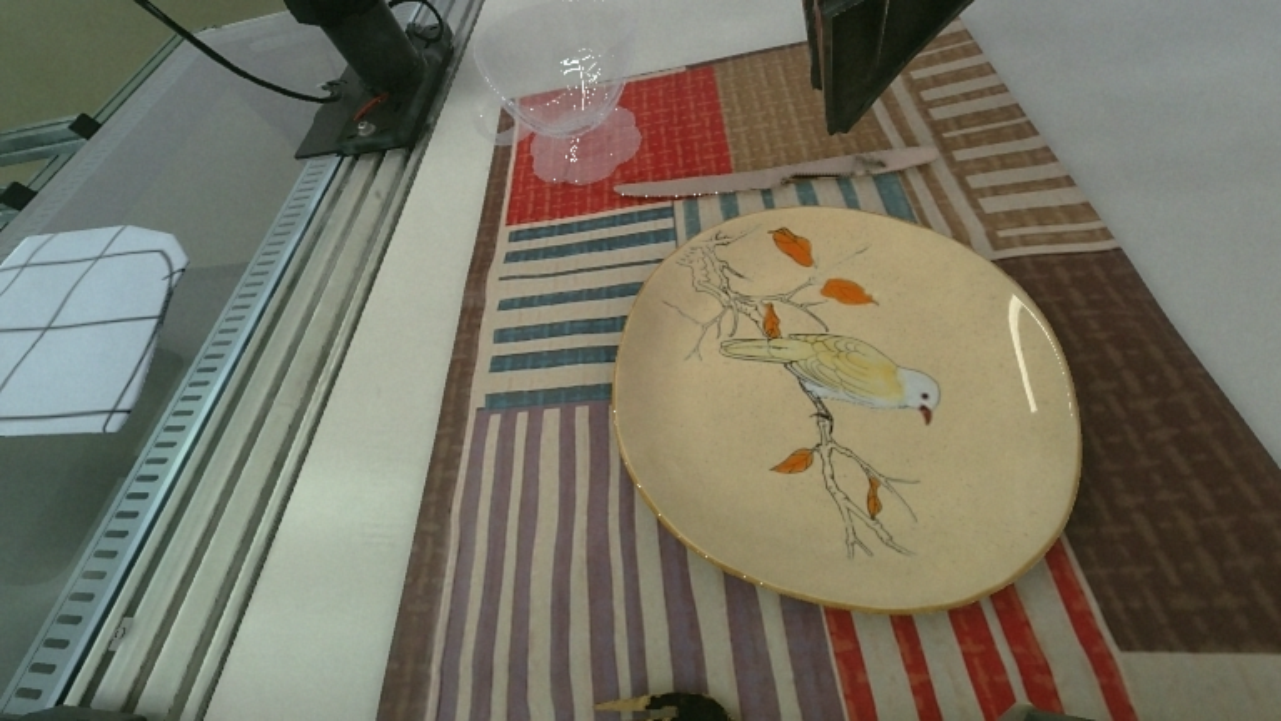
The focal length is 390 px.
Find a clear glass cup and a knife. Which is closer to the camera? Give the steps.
Clear glass cup: pixel (567, 49), depth ≈ 30.0 cm
Knife: pixel (798, 172), depth ≈ 26.7 cm
Depths: 26.7 < 30.0
Closer to the camera: knife
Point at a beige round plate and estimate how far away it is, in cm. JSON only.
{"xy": [811, 446], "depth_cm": 18.5}
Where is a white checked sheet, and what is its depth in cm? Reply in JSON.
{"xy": [92, 316], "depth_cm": 32.7}
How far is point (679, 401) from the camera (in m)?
0.203
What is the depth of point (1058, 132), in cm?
25.4
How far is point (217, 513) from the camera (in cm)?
24.2
